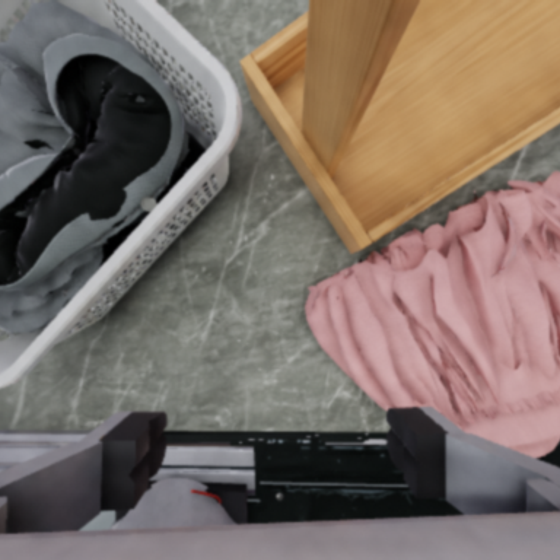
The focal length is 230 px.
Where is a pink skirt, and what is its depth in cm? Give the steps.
Pixel: (489, 328)
Edge pixels: (426, 229), (552, 448)
Apparent span = √((552 − 426)² + (448 − 229)²) = 253 px
Physical span ≈ 28.4 cm
Depth = focal length × physical span ÷ apparent span = 230 × 28.4 ÷ 253 = 25.8 cm
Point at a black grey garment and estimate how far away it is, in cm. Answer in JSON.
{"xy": [50, 218], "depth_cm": 20.9}
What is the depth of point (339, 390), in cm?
28.9
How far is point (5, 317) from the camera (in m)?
0.222
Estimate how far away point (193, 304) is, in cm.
29.9
